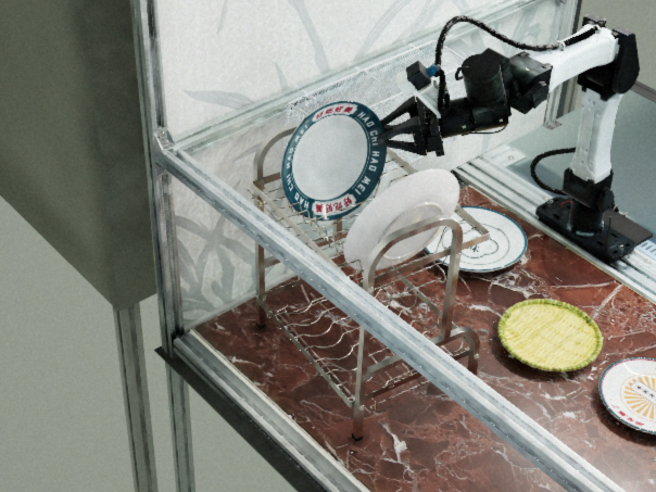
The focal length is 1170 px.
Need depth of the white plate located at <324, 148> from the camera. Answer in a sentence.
Its depth is about 6.1 feet.

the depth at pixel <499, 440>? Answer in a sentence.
The camera is 6.2 feet from pixel <499, 440>.

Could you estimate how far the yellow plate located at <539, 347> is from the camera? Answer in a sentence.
That's 6.8 feet.

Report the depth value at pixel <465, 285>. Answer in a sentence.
The depth is 7.2 feet.

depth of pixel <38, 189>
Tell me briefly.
Roughly 7.5 feet.

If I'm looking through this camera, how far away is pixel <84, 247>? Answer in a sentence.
I'd say 7.3 feet.

